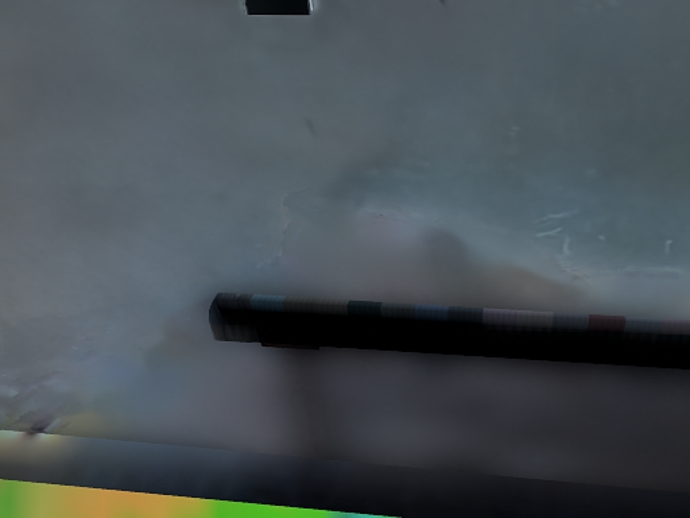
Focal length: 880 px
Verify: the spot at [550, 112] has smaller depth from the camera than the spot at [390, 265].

Yes

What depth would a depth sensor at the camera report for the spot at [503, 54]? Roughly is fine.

110 cm

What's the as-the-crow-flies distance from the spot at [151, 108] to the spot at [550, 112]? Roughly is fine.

55 cm

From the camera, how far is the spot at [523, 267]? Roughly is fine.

135 cm

